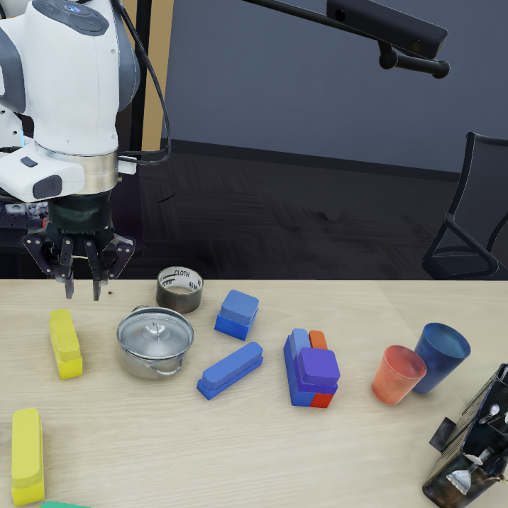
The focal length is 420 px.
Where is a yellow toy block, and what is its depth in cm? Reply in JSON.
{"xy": [31, 443], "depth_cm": 50.4}
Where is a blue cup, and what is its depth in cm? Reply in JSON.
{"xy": [436, 356], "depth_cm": 72.4}
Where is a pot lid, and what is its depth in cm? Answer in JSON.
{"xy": [143, 335], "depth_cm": 67.2}
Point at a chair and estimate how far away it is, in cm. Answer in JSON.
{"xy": [475, 215], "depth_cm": 192.6}
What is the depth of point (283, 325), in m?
0.86
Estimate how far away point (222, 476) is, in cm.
58.5
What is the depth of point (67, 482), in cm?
53.3
